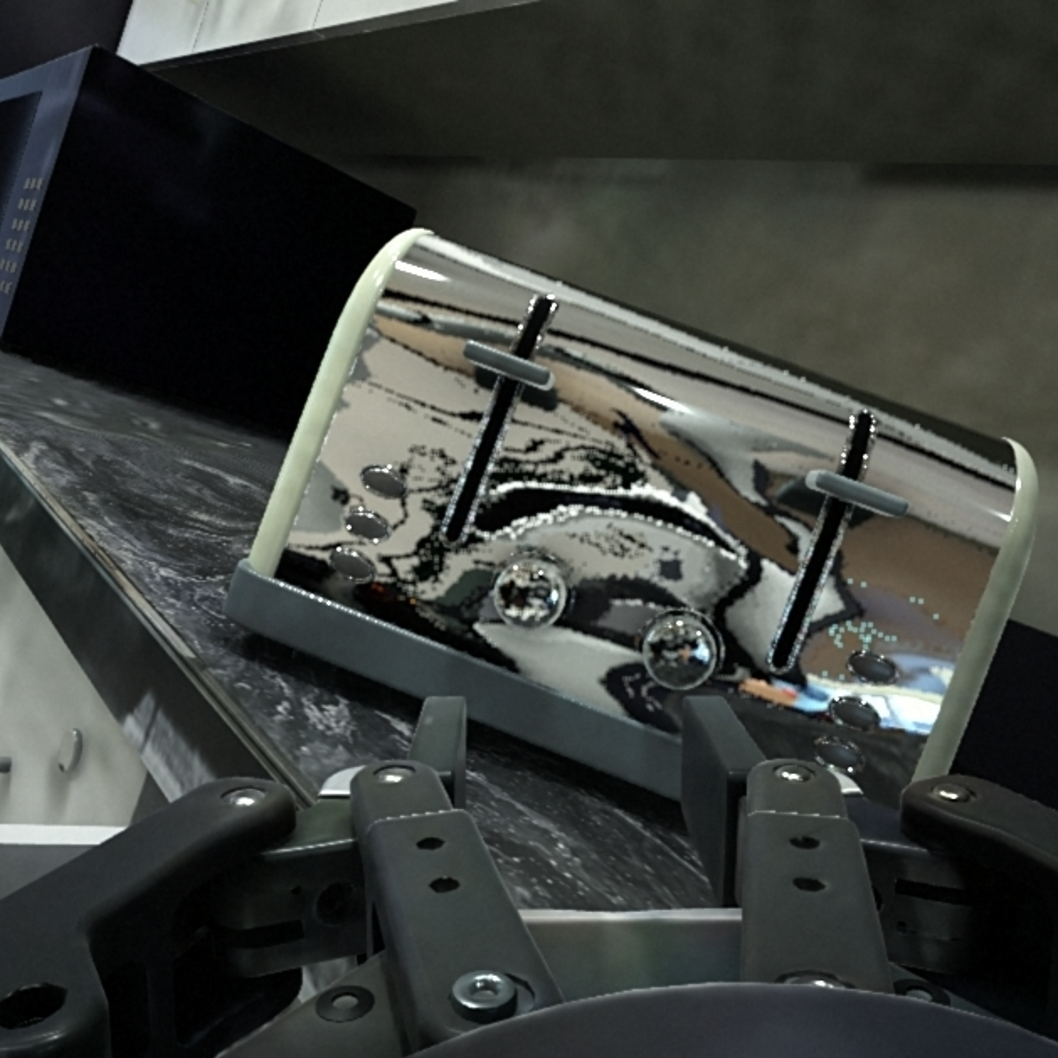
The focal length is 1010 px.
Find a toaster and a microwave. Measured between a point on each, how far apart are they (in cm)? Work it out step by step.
Toaster: pixel (856, 529), depth ≈ 34.9 cm
Microwave: pixel (184, 199), depth ≈ 116.1 cm
Gap in the image plane ≈ 63.3 cm
Depth gap = 116.1 - 34.9 = 81.2 cm
Distance = √(gap in the image plane² + depth gap²) = √(63.3² + 81.2²) = 103.0 cm
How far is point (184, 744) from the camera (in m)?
0.33
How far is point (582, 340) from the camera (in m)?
0.36
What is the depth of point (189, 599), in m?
0.42
